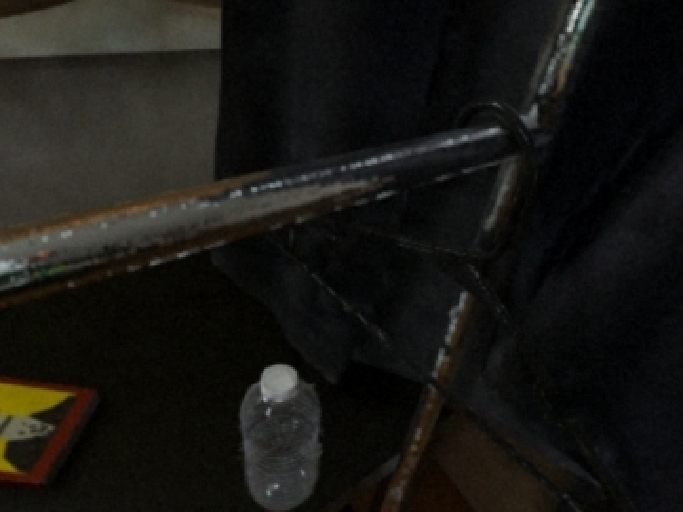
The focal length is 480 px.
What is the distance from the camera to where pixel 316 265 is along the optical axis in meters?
0.49

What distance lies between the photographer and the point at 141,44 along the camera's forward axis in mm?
854

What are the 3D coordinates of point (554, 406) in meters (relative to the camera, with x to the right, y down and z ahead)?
(0.175, 0.123, 0.348)

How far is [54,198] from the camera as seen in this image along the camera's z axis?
3.216 feet

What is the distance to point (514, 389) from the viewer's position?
38.2 centimetres

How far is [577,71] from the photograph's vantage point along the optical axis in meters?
0.24

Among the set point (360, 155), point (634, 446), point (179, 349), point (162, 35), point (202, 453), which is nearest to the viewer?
point (360, 155)

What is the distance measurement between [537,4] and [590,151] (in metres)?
0.12

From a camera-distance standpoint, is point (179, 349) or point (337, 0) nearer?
point (337, 0)

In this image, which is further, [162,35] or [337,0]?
[162,35]

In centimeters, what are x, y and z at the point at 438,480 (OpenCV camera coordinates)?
(21.8, 49.0, 95.5)

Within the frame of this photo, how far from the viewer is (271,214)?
18.1cm

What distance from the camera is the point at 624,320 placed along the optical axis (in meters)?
0.27

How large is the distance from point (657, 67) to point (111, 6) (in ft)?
2.54

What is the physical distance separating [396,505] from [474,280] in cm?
43.3

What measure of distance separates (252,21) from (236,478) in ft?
1.40

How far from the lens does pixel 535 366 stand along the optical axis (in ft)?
0.94
